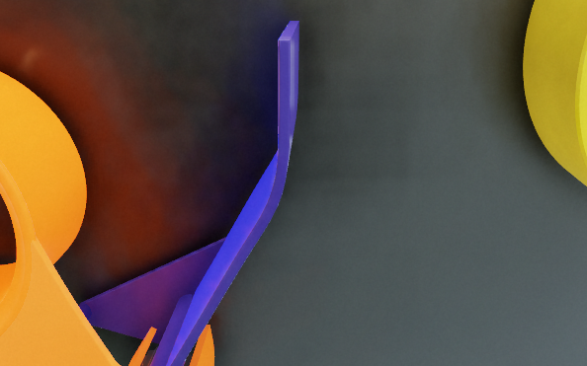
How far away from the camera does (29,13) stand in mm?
178

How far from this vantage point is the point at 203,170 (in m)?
0.200

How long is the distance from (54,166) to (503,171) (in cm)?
14.8

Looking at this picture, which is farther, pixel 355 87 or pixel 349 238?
pixel 349 238

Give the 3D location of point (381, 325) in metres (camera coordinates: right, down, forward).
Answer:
(0.036, 0.058, 0.231)

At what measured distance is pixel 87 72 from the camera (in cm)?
18.6

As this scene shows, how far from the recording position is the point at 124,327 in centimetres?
21.8

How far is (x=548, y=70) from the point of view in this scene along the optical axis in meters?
0.172

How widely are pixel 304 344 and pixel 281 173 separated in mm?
117

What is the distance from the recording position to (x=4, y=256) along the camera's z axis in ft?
0.687

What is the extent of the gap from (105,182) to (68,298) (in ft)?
0.186

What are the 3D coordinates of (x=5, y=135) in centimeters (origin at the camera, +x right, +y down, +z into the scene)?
(-7.5, -1.2, 15.5)

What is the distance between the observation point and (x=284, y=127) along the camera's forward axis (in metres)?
0.135

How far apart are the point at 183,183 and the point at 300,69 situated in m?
0.056

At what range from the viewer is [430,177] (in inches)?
8.11

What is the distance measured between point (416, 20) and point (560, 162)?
70mm

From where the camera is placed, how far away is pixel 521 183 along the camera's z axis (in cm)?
20.9

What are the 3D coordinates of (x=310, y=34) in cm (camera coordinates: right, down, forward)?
(0.6, -4.6, 18.4)

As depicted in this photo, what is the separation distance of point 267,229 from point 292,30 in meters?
0.082
